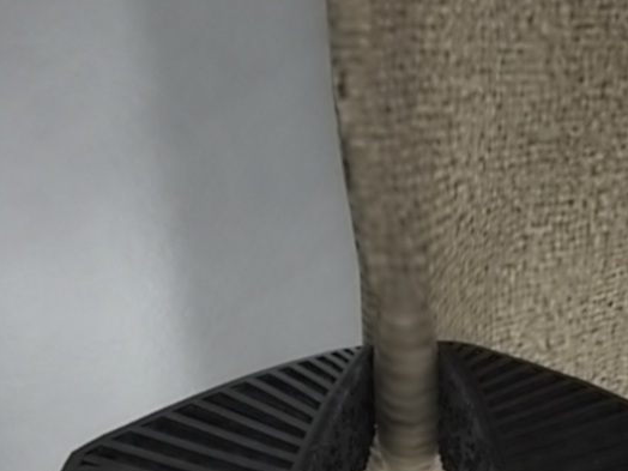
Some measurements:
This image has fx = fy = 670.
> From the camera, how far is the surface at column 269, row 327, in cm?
The surface at column 269, row 327 sits about 18.0 cm away.
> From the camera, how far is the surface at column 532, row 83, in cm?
The surface at column 532, row 83 sits about 13.6 cm away.
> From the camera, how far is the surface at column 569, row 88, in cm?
The surface at column 569, row 88 sits about 14.0 cm away.
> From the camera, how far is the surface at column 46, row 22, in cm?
The surface at column 46, row 22 sits about 16.1 cm away.
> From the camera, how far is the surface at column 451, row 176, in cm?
The surface at column 451, row 176 sits about 12.1 cm away.
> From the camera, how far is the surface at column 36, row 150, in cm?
The surface at column 36, row 150 sits about 16.9 cm away.
